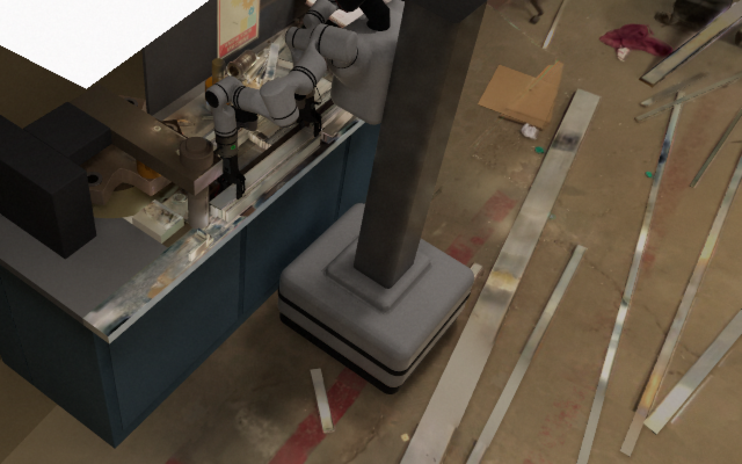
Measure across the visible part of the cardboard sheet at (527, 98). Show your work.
Actual size ≈ 33.8 cm
Endpoints: (488, 84), (550, 107)
Size in pixels = √((550 - 488)² + (107 - 84)²) = 66 px
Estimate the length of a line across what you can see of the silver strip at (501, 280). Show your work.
Actual size ≈ 12.8 cm
Endpoints: (489, 275), (518, 288)
Size in pixels = √((518 - 489)² + (288 - 275)²) = 32 px
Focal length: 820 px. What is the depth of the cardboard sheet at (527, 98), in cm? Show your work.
Depth = focal length × actual size / size in pixels = 820 × 33.8 / 66 = 419.9 cm
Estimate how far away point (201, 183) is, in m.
2.087
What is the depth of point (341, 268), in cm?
283.0
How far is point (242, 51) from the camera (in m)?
2.800
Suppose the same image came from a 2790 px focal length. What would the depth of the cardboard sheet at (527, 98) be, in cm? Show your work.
Depth = focal length × actual size / size in pixels = 2790 × 33.8 / 66 = 1428.8 cm
